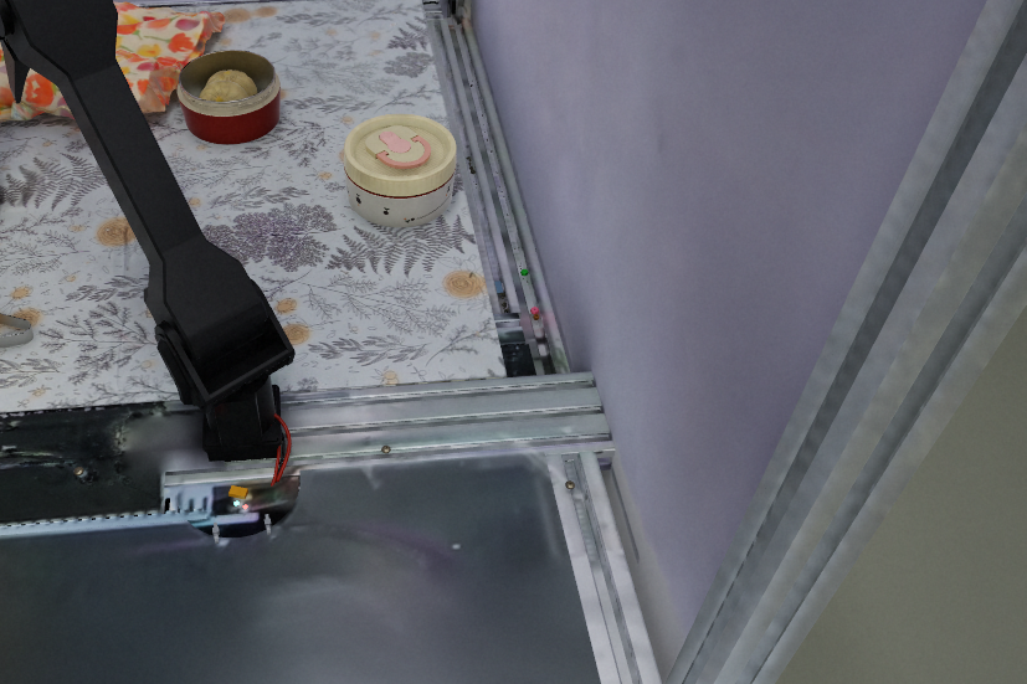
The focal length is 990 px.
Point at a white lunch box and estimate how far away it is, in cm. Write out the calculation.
Position in the image: (395, 211)
Edge pixels: (348, 197), (452, 198)
Apparent size = √((452 - 348)² + (198 - 197)²) = 104 px
Actual size ≈ 11.0 cm
Distance = focal length · actual size / apparent size = 990 · 11.0 / 104 = 104.7 cm
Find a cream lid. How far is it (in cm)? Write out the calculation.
Position in the image: (393, 159)
Edge pixels: (343, 155), (455, 155)
Apparent size = 455 - 343 = 112 px
Actual size ≈ 11.4 cm
Distance = focal length · actual size / apparent size = 990 · 11.4 / 112 = 100.8 cm
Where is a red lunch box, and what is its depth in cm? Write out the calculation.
Position in the image: (221, 129)
Edge pixels: (177, 97), (280, 97)
Apparent size = 280 - 177 = 103 px
Actual size ≈ 11.7 cm
Distance = focal length · actual size / apparent size = 990 · 11.7 / 103 = 112.5 cm
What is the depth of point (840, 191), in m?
0.444
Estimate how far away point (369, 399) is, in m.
0.883
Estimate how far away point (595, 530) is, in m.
0.796
